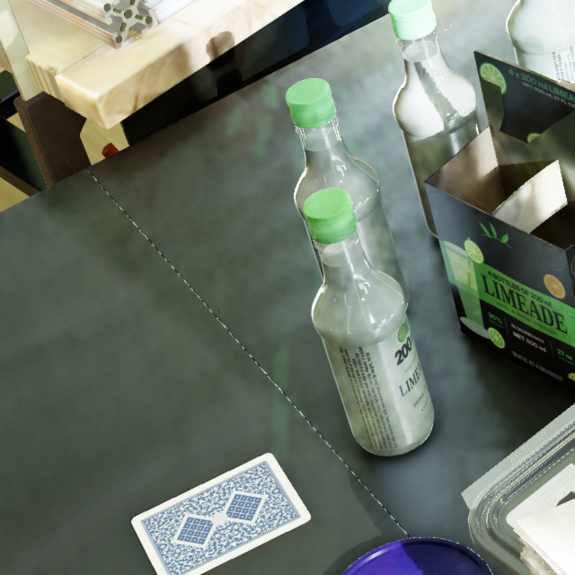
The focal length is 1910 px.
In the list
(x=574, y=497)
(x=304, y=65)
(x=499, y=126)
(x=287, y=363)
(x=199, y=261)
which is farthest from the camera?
(x=304, y=65)

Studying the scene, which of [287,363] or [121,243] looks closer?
[287,363]

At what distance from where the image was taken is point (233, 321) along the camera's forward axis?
1.191 m

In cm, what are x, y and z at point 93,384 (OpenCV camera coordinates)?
(-11.9, 5.9, 117.8)

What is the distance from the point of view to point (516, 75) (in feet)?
3.377

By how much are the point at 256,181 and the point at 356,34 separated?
175 mm

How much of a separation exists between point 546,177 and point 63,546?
1.111 feet

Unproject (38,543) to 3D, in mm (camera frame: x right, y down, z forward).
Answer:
(-141, 145, 1083)

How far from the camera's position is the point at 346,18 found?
147.5cm

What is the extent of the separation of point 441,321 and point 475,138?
0.123 m

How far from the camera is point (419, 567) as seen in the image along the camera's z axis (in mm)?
987

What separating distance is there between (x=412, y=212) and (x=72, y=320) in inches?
9.05

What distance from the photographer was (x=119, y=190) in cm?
133.4

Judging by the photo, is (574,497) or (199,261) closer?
(574,497)

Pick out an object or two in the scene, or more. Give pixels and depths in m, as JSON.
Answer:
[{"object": "bottle", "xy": [358, 326], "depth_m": 1.000}, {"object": "single playing card", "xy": [258, 500], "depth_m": 1.061}]

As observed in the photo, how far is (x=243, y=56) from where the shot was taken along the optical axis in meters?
1.426

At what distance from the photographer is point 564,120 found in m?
1.016

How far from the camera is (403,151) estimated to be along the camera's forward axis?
128.2cm
